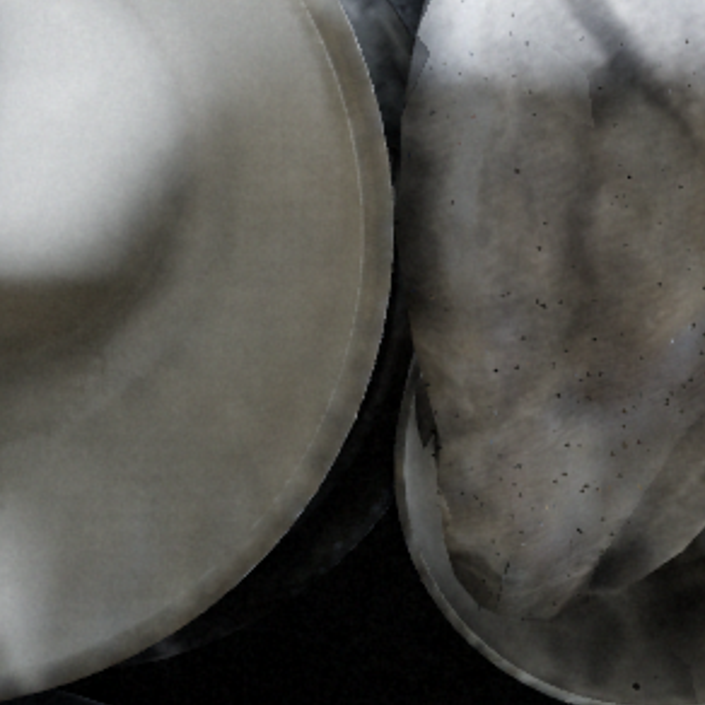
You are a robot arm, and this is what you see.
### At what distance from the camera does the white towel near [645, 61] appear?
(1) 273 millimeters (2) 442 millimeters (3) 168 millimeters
1

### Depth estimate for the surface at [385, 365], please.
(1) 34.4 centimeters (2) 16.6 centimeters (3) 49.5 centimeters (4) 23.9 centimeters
1

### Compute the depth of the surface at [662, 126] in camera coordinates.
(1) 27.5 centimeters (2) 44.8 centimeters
1

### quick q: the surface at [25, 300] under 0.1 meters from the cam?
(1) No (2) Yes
1

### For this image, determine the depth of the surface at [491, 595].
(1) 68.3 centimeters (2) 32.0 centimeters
2

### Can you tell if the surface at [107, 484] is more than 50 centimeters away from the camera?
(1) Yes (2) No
2

